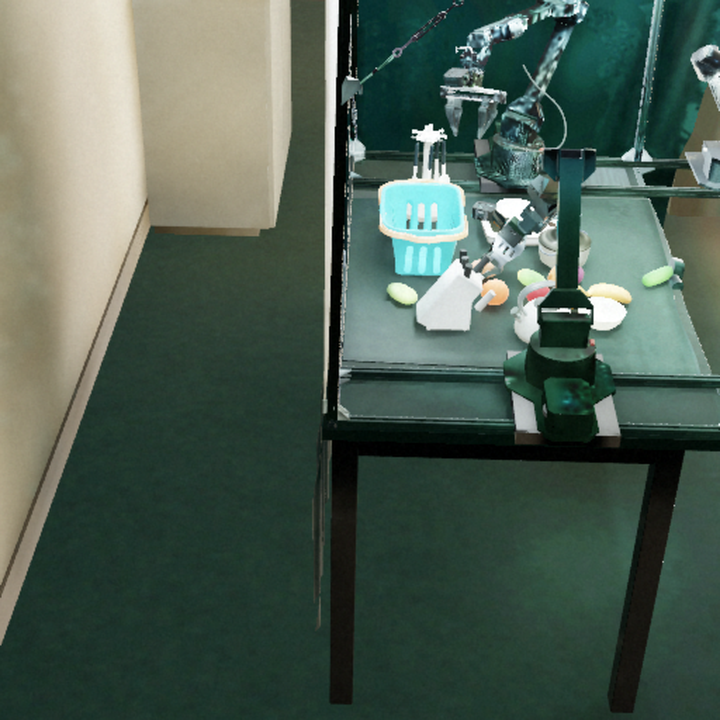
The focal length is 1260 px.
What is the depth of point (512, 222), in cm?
269.3
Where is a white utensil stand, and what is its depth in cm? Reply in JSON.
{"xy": [428, 131], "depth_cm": 296.3}
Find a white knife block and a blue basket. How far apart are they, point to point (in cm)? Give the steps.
White knife block: at (433, 308), depth: about 257.1 cm
Blue basket: at (414, 256), depth: about 275.8 cm
Offset across the image: about 12.6 cm
Depth offset = 275.8 - 257.1 = 18.7 cm
Distance = sqrt(offset across the image^2 + depth offset^2) = sqrt(12.6^2 + 18.7^2) = 22.5 cm
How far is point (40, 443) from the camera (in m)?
3.20
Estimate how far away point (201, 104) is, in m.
4.29
